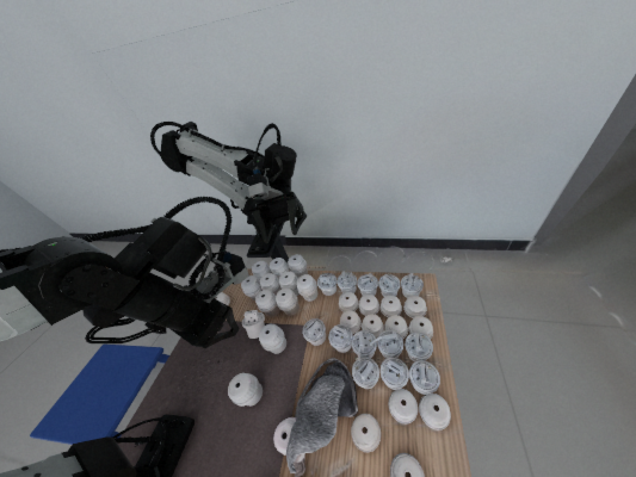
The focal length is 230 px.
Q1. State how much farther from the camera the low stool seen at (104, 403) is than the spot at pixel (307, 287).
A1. Approximately 243 mm.

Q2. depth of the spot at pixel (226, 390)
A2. The depth is 477 mm.

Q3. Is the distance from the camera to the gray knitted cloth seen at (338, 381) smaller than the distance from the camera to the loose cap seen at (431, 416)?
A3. No

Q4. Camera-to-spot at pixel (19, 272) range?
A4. Looks like 208 mm.

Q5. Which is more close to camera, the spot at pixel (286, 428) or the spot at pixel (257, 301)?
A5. The spot at pixel (286, 428), it seems.

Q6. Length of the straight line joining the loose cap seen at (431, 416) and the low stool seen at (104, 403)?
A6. approx 994 mm

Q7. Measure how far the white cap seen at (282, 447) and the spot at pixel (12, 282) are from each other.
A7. Estimated: 387 mm.

